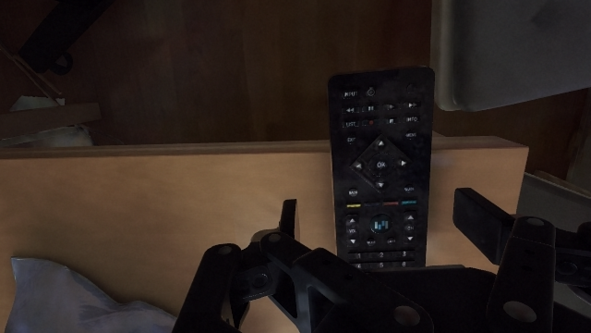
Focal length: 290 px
Operator: The surface at column 69, row 275 - right of the hand or not? Write 1 for yes and 0 for no.
Robot: 0
Operator: How far laterally do the gripper fingers have to travel to be aligned with the surface at column 235, row 173? A rough figure will do.
Robot: 0.09 m left
Operator: So is the surface at column 265, row 181 left of the fingers, or right of them?
Robot: left
